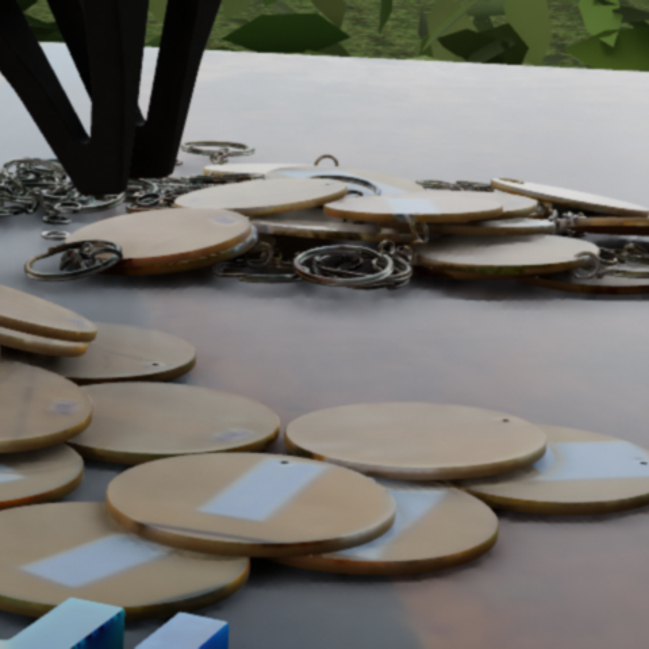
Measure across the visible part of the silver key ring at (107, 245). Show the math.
Real size ≈ 2.6 cm
Edges: (24, 272), (121, 248)
Size in pixels = sqrt((121 - 24)^2 + (272 - 248)^2) = 100 px
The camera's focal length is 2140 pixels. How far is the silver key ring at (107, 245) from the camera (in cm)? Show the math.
Distance from the camera = focal length * real size / size in pixels = 2140 * 2.6 / 100 = 55.6 cm
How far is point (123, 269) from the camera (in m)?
0.558
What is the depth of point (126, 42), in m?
0.540
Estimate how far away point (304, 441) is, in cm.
41.0
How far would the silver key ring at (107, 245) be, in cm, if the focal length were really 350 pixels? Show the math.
Distance from the camera = focal length * real size / size in pixels = 350 * 2.6 / 100 = 9.1 cm
